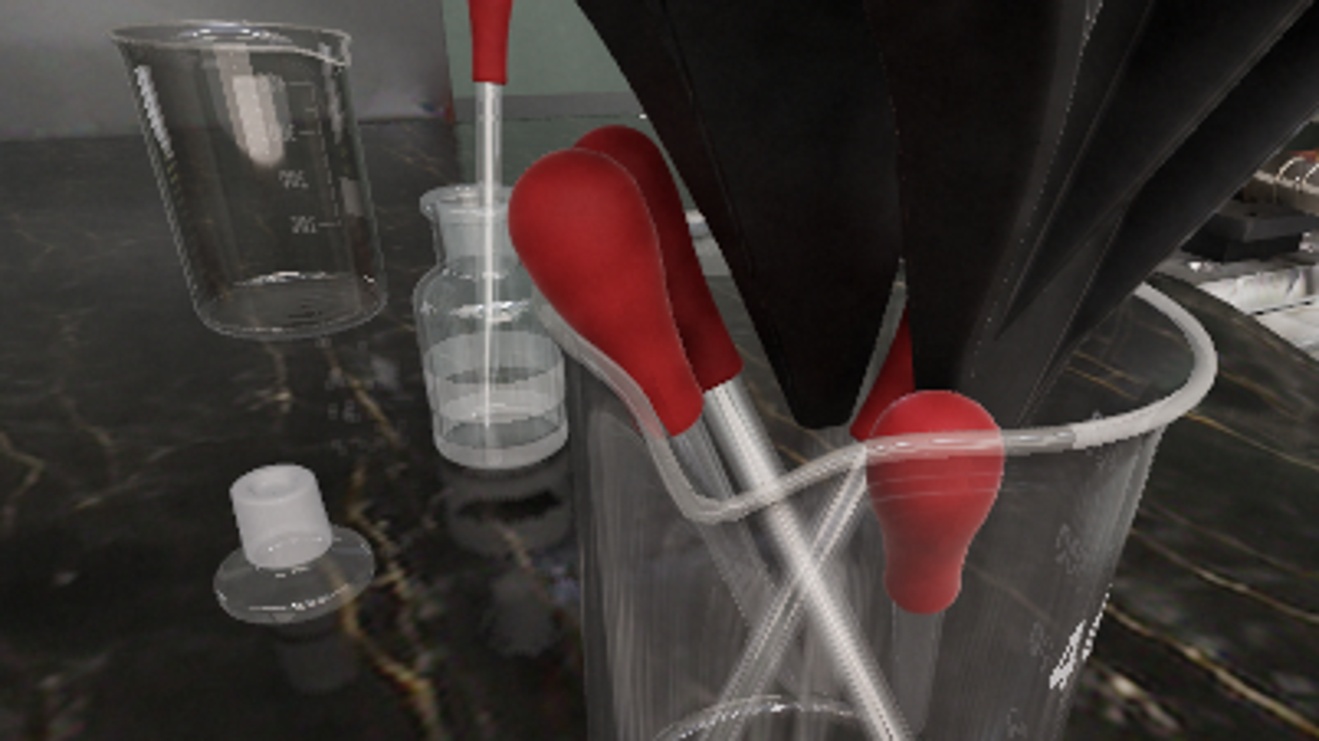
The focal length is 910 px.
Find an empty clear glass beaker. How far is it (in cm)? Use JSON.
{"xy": [277, 86], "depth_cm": 32.9}
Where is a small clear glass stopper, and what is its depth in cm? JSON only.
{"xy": [303, 572], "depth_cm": 22.9}
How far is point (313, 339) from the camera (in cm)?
37.9
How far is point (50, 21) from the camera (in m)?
0.681
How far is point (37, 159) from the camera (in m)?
0.627
